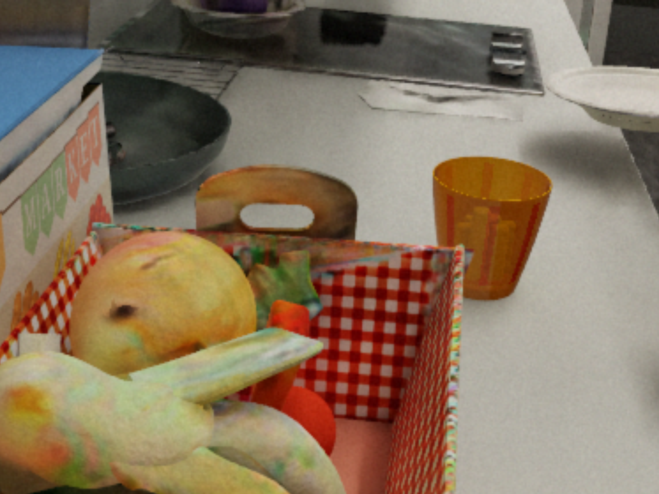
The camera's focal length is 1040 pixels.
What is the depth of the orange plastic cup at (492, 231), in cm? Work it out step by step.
Real size ≈ 10.1 cm
Edges: (492, 157), (492, 299)
Apparent size = 299 − 157 = 142 px
Distance from the camera = focal length × real size / apparent size = 1040 × 10.1 / 142 = 74.0 cm
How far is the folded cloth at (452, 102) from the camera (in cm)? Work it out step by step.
Real size ≈ 17.5 cm
Edges: (356, 92), (522, 110)
Apparent size = √((522 − 356)² + (110 − 92)²) = 167 px
Distance from the camera = focal length × real size / apparent size = 1040 × 17.5 / 167 = 109.0 cm
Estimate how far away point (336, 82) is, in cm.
112.4
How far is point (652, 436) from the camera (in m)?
0.571
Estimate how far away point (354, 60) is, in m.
1.189
